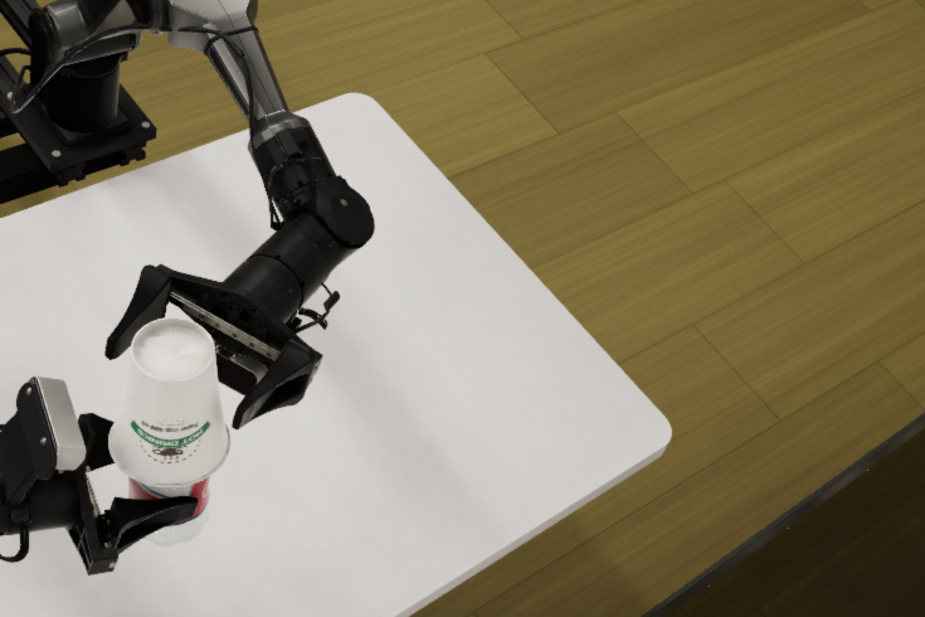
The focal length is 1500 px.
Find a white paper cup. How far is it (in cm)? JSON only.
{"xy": [178, 412], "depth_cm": 106.1}
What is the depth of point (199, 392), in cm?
105.8
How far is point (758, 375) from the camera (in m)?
2.773
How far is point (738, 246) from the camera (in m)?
2.964
